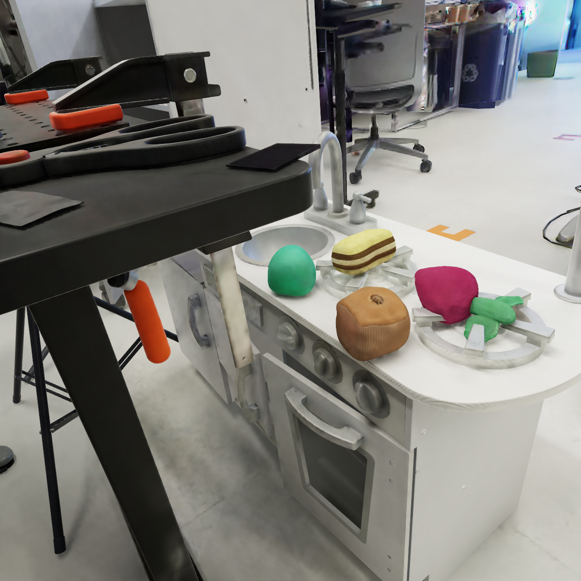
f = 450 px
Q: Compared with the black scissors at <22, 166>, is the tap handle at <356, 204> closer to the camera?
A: No.
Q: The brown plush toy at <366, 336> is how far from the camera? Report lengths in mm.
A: 437 mm, roughly.
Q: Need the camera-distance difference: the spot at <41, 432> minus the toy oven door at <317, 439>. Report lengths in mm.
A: Just about 175 mm.
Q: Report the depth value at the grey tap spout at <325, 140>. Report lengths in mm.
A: Roughly 685 mm.
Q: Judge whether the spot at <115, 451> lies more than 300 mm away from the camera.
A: Yes.
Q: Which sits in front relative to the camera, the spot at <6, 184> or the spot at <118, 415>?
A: The spot at <6, 184> is in front.
